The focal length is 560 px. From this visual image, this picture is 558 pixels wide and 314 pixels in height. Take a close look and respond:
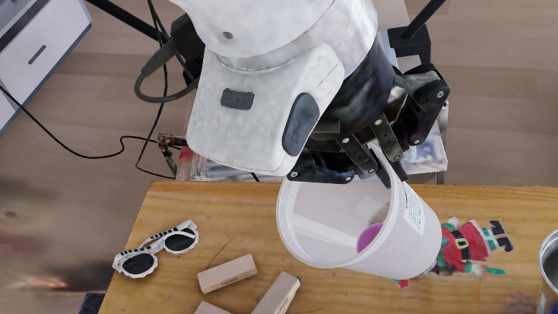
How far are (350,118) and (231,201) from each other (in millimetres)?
500

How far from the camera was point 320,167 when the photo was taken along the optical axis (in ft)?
1.375

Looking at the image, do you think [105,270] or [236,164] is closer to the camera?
[236,164]

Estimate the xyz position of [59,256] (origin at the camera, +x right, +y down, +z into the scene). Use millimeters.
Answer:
(-817, 371, 2026)

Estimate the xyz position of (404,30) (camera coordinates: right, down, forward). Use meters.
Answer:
(0.297, -0.301, 1.350)

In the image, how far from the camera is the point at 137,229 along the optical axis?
81.1 cm

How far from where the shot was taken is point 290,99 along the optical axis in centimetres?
27.4

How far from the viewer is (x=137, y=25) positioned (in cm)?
124.9

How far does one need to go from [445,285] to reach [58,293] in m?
1.615

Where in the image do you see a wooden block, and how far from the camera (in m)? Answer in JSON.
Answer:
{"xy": [278, 299], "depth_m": 0.660}

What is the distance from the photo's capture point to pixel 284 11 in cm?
25.7

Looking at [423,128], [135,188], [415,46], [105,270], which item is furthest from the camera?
[135,188]

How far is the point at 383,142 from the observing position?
0.401m

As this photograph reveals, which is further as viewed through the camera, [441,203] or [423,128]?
[441,203]

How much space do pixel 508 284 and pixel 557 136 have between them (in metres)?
1.530

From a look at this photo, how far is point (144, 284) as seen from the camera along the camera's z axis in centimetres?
74.2

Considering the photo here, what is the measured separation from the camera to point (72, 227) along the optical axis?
211.3 centimetres

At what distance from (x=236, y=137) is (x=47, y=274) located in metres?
1.933
